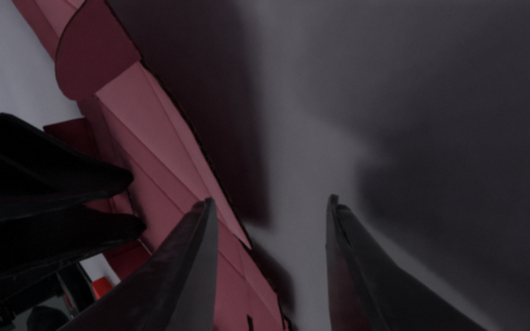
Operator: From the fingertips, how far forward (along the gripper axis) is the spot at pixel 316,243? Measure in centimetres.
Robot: 0.7 centimetres
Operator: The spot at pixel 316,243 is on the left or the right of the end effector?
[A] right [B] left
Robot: A
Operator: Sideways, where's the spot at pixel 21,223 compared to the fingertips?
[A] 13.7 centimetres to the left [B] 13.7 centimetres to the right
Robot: A
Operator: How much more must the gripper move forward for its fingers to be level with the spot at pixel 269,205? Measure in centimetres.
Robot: 2.4 centimetres
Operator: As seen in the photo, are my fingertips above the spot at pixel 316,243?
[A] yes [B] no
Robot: A
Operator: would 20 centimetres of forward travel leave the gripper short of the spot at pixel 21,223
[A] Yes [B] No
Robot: B
